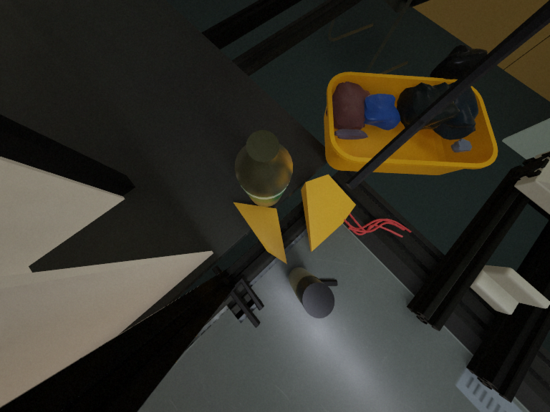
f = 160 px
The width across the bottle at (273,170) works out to 5.6cm.
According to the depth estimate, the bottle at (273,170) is 13.7cm from the camera.
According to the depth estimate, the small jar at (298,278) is 19.9cm from the camera.
